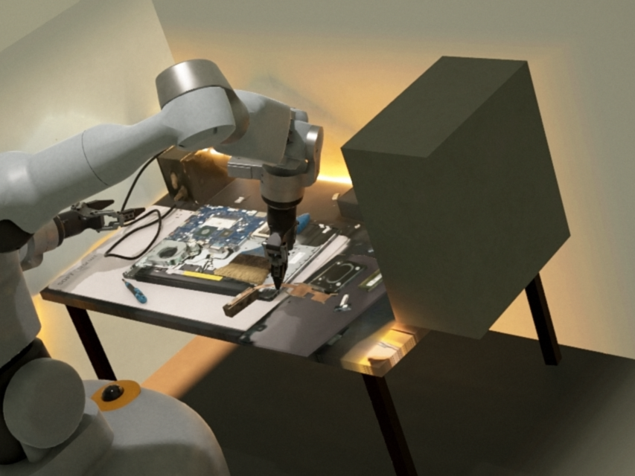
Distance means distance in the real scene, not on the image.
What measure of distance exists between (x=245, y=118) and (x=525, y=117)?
512 millimetres

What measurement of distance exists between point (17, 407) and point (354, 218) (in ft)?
2.554

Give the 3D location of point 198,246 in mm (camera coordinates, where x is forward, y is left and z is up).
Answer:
(2935, 229, -16)

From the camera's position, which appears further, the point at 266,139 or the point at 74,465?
the point at 74,465

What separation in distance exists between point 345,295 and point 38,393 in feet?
1.813

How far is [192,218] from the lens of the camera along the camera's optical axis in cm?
303.7

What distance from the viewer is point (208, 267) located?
9.320 ft

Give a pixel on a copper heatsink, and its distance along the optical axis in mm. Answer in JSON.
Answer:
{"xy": [230, 312], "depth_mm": 2563}

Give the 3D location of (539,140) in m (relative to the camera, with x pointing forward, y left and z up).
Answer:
(2.483, -0.360, 0.157)

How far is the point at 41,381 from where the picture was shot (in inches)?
94.61

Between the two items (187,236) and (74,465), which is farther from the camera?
(187,236)

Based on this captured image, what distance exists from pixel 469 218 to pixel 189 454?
2.019 ft

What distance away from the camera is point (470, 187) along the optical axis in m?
2.344

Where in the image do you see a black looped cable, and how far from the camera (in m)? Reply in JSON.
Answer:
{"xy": [129, 233], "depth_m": 3.071}

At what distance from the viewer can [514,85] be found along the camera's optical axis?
2.411m

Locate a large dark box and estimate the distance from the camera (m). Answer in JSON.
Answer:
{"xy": [431, 155], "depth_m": 2.257}

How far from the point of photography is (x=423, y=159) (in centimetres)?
225.5

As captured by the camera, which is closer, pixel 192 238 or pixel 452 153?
pixel 452 153

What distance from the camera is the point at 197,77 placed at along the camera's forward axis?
2.063 metres

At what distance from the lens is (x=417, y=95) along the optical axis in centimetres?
244.0
